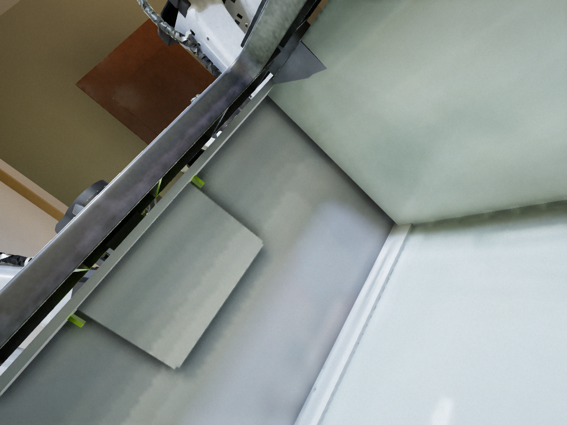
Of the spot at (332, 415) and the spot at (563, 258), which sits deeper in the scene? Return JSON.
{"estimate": "spot at (332, 415)"}

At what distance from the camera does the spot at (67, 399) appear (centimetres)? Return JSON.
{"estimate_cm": 14.9}

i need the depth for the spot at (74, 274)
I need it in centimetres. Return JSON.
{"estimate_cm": 16.1}

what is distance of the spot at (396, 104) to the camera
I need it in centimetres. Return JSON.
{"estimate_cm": 16.7}

